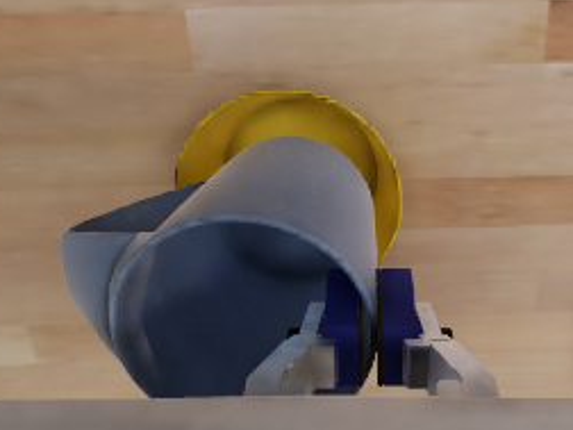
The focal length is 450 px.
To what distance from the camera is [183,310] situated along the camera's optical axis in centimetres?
18.3

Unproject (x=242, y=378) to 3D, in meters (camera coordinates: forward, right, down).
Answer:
(0.174, -0.014, 0.060)

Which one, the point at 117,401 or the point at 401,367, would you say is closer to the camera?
the point at 117,401

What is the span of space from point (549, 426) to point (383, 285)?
6.7 cm

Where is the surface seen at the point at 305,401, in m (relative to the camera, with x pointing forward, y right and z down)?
(0.090, 0.005, 0.036)

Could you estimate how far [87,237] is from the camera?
0.153m

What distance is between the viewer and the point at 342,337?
12.3cm

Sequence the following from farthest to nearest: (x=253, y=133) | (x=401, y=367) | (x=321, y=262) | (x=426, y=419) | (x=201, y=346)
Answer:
(x=253, y=133) → (x=321, y=262) → (x=201, y=346) → (x=401, y=367) → (x=426, y=419)

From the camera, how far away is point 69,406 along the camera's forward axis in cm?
9.7

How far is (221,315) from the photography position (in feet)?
0.653

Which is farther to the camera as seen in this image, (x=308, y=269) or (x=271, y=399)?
(x=308, y=269)

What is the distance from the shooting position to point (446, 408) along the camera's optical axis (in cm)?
8.3

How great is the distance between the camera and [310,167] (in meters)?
0.167

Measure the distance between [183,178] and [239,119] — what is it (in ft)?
0.163

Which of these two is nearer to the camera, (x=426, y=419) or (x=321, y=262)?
(x=426, y=419)

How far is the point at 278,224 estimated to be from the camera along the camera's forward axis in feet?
0.399

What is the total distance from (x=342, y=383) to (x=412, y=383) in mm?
20

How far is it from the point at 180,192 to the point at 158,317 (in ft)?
0.224

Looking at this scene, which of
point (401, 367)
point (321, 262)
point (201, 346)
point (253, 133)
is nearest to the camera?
point (401, 367)

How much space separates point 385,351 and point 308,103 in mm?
173

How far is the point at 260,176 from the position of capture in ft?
0.495

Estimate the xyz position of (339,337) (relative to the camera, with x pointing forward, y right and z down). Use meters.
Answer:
(0.123, 0.016, 0.033)

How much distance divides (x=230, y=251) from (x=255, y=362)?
0.216 feet
